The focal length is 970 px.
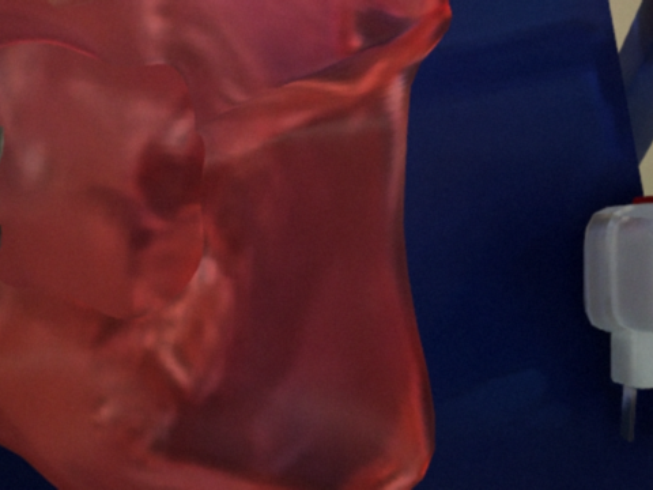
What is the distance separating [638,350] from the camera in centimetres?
30.2

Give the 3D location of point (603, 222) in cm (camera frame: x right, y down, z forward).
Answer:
(8.7, -0.7, 30.4)

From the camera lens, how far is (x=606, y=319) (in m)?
0.30

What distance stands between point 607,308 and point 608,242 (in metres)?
0.02

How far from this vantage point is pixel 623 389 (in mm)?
312

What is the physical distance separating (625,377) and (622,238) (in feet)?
0.15

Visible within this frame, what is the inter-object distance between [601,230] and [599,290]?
0.062 ft

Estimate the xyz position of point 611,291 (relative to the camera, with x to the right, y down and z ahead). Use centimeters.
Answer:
(8.9, 1.5, 30.1)

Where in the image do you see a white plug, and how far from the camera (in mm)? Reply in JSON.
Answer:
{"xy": [644, 266], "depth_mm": 284}

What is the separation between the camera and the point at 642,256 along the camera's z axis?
284 millimetres

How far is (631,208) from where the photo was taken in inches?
11.83

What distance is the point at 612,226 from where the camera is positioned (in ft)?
0.98

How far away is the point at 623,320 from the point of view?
298 millimetres

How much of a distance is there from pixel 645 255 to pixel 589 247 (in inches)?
1.13

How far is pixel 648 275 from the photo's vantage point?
28.2 cm
